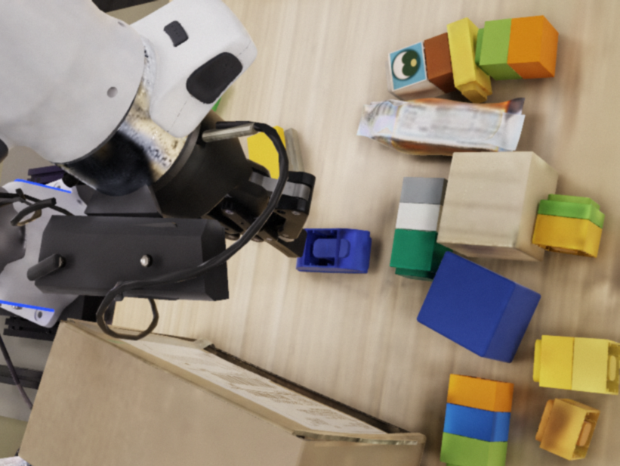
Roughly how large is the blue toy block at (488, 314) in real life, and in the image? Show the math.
True size ≈ 7.0 cm
Edges: (429, 288), (525, 331)
Size in pixels = √((525 − 429)² + (331 − 288)²) = 105 px
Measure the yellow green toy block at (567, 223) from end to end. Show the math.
True size ≈ 4.3 cm
Edges: (536, 218), (601, 230)
Size in pixels = √((601 − 536)² + (230 − 218)²) = 66 px
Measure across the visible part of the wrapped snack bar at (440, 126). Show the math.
True size ≈ 4.1 cm
Edges: (440, 98), (440, 155)
Size in pixels = 155 − 98 = 57 px
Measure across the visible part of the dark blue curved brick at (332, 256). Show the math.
True size ≈ 3.7 cm
Edges: (332, 273), (334, 228)
Size in pixels = √((334 − 332)² + (273 − 228)²) = 45 px
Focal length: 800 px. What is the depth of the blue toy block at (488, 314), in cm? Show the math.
Distance = focal length × true size ÷ size in pixels = 800 × 7.0 ÷ 105 = 53.3 cm
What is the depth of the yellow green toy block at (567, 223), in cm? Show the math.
Distance = focal length × true size ÷ size in pixels = 800 × 4.3 ÷ 66 = 52.1 cm
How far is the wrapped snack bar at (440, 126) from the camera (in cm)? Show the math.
Distance = focal length × true size ÷ size in pixels = 800 × 4.1 ÷ 57 = 57.5 cm
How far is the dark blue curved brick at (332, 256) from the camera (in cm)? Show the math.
Distance = focal length × true size ÷ size in pixels = 800 × 3.7 ÷ 45 = 65.8 cm
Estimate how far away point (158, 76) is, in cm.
43.2
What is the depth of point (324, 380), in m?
0.629
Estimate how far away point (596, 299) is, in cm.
51.5
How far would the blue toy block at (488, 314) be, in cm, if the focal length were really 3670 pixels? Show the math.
Distance = focal length × true size ÷ size in pixels = 3670 × 7.0 ÷ 105 = 244.7 cm
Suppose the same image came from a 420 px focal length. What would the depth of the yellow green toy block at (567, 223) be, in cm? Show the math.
Distance = focal length × true size ÷ size in pixels = 420 × 4.3 ÷ 66 = 27.4 cm
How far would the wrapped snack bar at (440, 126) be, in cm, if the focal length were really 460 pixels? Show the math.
Distance = focal length × true size ÷ size in pixels = 460 × 4.1 ÷ 57 = 33.1 cm
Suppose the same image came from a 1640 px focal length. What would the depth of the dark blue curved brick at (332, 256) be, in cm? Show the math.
Distance = focal length × true size ÷ size in pixels = 1640 × 3.7 ÷ 45 = 134.8 cm
